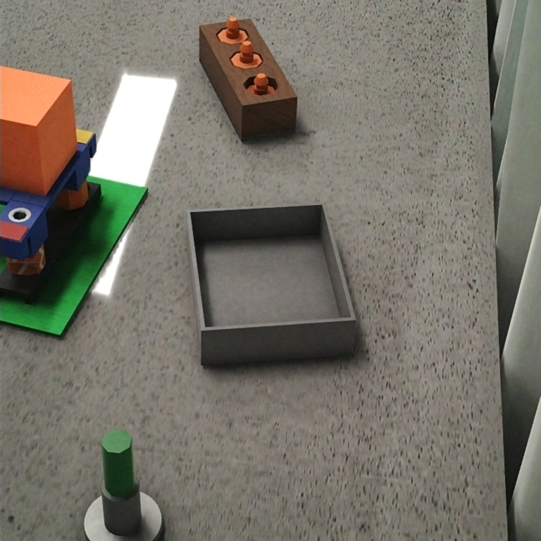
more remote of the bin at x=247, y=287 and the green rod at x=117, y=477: the bin
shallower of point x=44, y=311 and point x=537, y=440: point x=537, y=440
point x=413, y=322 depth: 830 millimeters
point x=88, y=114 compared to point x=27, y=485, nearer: point x=27, y=485
